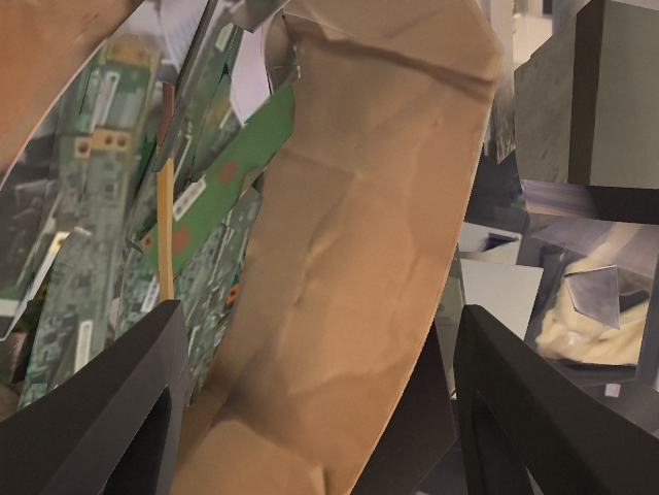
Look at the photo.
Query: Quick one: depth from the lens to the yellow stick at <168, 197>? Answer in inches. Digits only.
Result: 13.6
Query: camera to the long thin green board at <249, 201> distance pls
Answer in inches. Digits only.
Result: 16.0
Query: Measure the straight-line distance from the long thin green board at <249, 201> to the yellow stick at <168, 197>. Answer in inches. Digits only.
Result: 2.7
